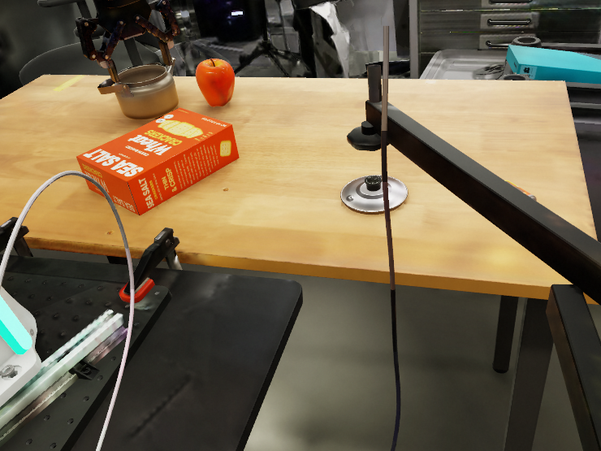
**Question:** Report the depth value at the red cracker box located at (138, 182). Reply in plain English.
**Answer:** The depth is 80.1 centimeters.

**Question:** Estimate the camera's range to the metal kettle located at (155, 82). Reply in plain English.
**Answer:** Depth: 107.3 centimeters.

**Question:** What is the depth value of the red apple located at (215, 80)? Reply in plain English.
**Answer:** It's 106.0 centimeters away.

